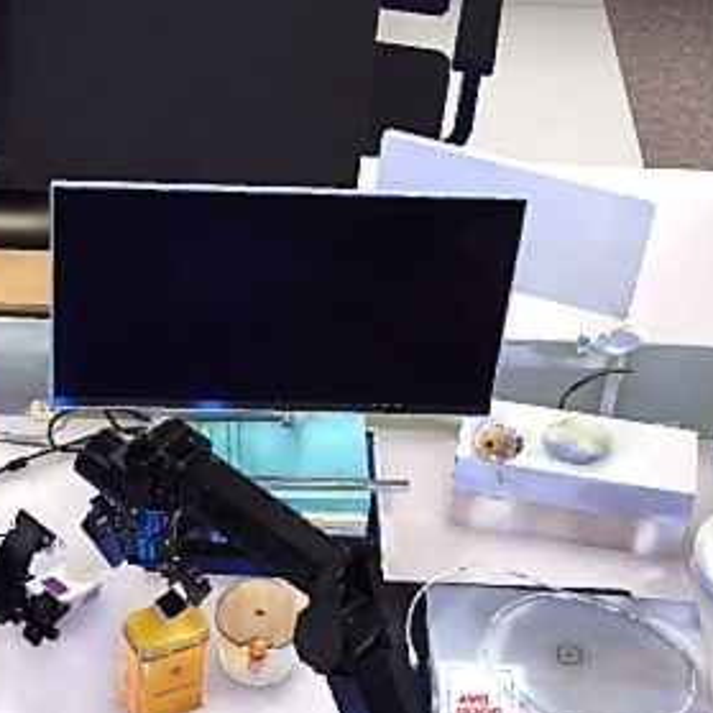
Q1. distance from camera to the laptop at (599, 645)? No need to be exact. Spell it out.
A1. Nine feet.

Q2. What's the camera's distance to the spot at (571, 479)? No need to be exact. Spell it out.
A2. Nine feet.

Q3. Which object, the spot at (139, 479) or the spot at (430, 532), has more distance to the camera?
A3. The spot at (430, 532).

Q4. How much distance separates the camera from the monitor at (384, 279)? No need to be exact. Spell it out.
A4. Nine feet.

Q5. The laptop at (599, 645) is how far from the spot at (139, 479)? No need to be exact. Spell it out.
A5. Two feet.

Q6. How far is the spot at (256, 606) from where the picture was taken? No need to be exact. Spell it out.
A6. Nine feet.

